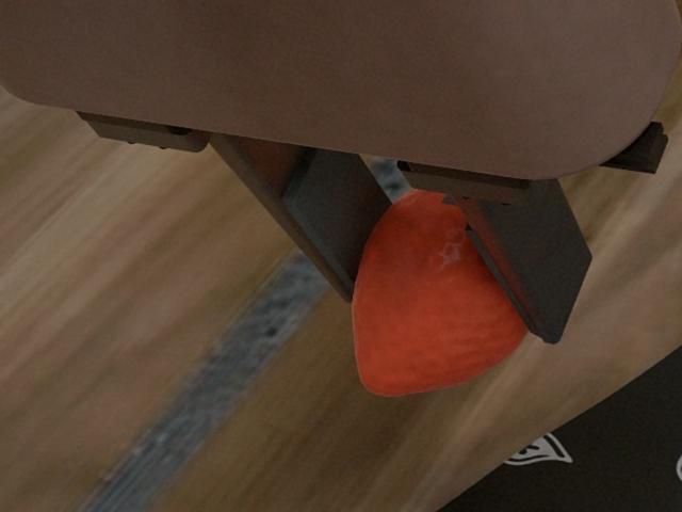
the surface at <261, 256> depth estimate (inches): 24
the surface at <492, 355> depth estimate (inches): 16
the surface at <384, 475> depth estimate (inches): 21
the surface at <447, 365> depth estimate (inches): 16
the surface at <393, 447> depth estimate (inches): 21
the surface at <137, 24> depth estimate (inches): 13
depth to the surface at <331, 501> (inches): 21
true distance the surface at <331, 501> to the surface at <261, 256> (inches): 4
